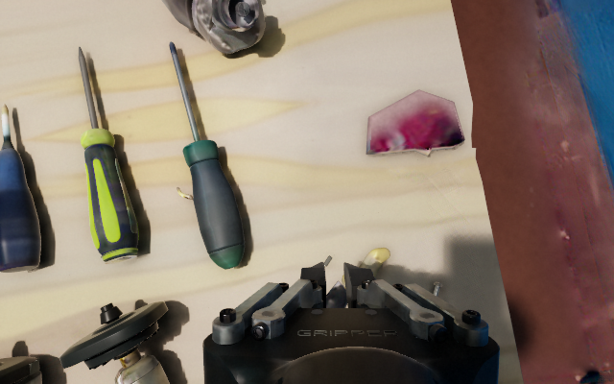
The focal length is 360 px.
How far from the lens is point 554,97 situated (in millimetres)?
864

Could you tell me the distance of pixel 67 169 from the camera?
0.348 metres

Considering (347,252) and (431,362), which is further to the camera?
(347,252)

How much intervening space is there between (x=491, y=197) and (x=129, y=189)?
30.12 inches

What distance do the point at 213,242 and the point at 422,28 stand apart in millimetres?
287

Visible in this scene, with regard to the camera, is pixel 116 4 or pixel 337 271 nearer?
pixel 337 271

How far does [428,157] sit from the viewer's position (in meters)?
0.338

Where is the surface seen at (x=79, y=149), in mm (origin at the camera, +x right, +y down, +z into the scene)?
(-221, -41, 351)

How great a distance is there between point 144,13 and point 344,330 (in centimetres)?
38.6

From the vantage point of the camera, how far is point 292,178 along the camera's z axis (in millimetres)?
339

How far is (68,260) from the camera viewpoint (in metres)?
0.333

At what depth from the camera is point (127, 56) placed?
36.6 cm

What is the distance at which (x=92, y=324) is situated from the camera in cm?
32.3

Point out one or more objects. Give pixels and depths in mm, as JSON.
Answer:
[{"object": "flat magenta slab", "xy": [433, 119], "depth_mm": 331}, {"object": "rotor", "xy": [110, 340], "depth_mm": 255}]

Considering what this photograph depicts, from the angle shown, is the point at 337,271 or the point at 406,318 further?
the point at 337,271

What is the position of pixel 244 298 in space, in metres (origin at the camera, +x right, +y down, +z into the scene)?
(-0.056, 0.094, 0.322)

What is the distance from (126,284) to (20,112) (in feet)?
0.672

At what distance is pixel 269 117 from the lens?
0.350 m
